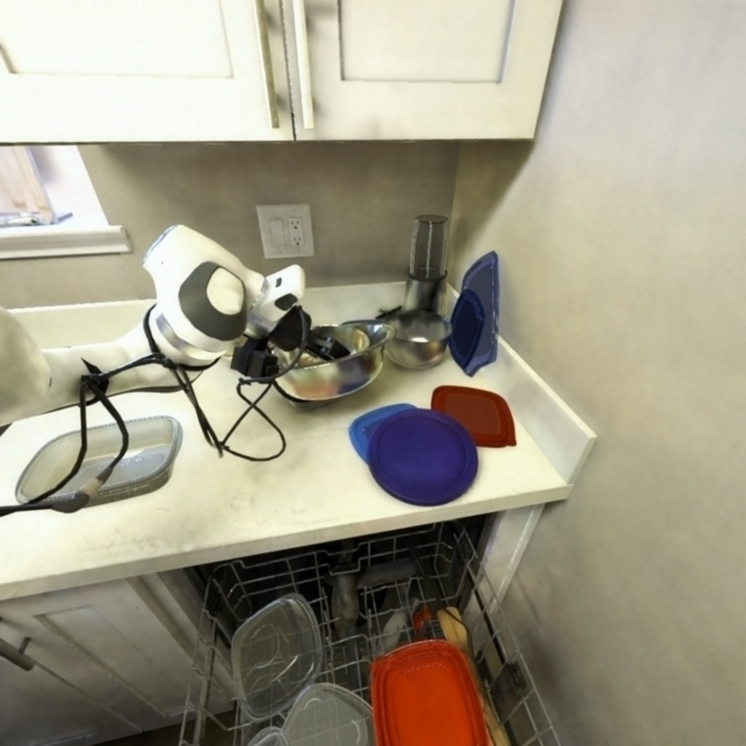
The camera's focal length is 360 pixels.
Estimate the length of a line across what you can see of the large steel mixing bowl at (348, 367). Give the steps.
Physical size ≈ 22.6 cm
Edges: (300, 398), (391, 326)
Apparent size = sqrt((391 - 300)^2 + (398 - 326)^2) = 116 px
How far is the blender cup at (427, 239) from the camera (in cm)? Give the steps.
Physical size ≈ 16.1 cm
Edges: (426, 282), (428, 214)
Apparent size = sqrt((428 - 426)^2 + (282 - 214)^2) = 68 px
Depth = focal length * physical size / apparent size = 360 * 16.1 / 68 = 85.2 cm
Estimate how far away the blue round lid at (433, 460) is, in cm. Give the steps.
Physical size ≈ 18.7 cm
Edges: (369, 439), (476, 475)
Apparent size = sqrt((476 - 369)^2 + (475 - 439)^2) = 113 px
Depth = focal length * physical size / apparent size = 360 * 18.7 / 113 = 59.6 cm
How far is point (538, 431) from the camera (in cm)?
64.8
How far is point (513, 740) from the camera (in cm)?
65.2
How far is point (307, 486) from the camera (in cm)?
58.6
